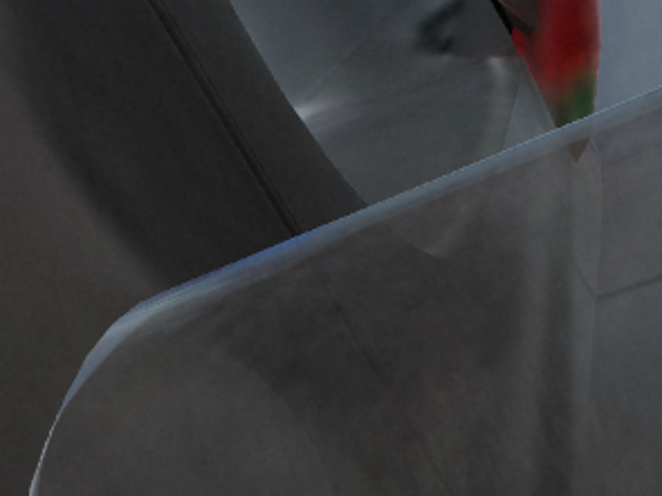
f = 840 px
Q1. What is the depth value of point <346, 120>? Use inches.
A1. around 19 inches

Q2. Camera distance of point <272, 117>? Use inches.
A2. around 6 inches

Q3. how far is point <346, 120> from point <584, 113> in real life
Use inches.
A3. around 6 inches

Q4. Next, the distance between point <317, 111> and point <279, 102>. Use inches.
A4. around 14 inches

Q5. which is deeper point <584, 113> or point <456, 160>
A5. point <584, 113>

